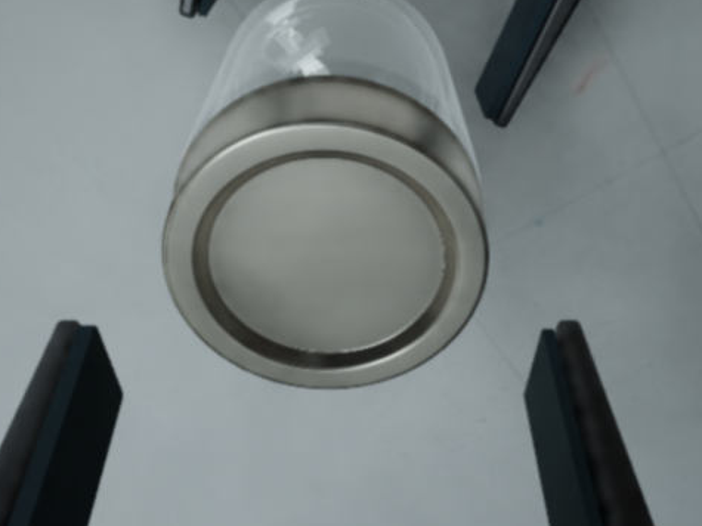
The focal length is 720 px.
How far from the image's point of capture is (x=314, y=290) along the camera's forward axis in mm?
164

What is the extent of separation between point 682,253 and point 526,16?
0.452ft

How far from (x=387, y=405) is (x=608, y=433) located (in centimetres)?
22.3

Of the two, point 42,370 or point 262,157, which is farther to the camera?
point 262,157

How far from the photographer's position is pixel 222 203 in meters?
0.15

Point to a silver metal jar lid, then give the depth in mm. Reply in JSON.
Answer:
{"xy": [370, 207], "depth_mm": 151}

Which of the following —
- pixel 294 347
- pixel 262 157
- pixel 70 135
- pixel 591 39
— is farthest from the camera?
pixel 70 135

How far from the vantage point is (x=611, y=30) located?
23.3 centimetres

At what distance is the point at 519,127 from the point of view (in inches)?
9.91

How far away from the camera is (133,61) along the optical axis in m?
0.24

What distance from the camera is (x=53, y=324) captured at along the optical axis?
0.30 meters

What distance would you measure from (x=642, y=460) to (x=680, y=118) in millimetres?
177

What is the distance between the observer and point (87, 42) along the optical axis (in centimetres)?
23.6

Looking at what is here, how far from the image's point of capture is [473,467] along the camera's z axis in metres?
0.35

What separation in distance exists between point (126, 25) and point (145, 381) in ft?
0.52

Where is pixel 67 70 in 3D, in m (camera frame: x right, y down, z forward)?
(-0.094, -0.064, 0.241)

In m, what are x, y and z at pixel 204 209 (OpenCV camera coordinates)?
(-0.030, -0.011, 0.148)

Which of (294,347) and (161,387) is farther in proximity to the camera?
(161,387)
